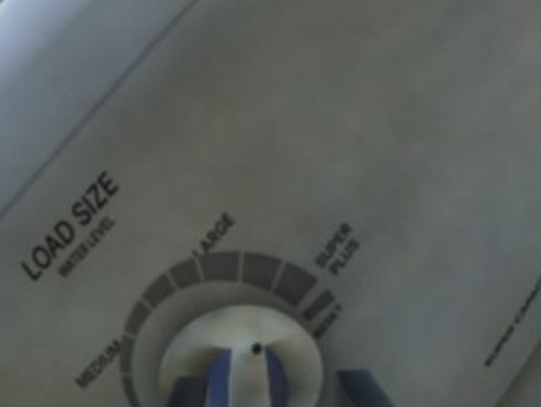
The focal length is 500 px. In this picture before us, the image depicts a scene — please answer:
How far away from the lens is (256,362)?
0.328 ft

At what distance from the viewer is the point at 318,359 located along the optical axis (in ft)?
0.39

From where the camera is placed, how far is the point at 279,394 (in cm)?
10.7

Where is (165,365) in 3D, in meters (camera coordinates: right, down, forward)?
(-0.023, 0.037, 0.109)

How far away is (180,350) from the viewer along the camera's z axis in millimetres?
107

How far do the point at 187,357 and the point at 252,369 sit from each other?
0.053ft

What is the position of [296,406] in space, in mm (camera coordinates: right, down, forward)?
(7, 49, 114)

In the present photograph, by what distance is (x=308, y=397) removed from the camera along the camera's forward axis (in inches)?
4.60

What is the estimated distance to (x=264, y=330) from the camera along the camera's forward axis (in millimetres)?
106

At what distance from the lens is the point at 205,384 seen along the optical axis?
8.4 centimetres

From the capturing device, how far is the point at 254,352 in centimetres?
10.0

